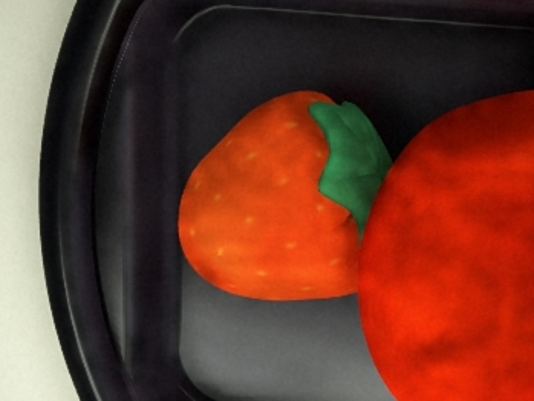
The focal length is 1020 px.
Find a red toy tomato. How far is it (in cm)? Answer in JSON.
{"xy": [508, 349], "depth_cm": 19.4}
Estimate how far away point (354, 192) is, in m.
0.229
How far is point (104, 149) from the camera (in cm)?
26.8
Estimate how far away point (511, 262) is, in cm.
19.1
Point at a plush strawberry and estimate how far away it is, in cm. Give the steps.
Pixel: (247, 218)
Edge pixels: (254, 298), (311, 92)
Size in pixels = sqrt((311 - 254)^2 + (298 - 92)^2) = 214 px
Physical size: about 5.1 cm
Depth = focal length * physical size / size in pixels = 1020 * 5.1 / 214 = 24.3 cm
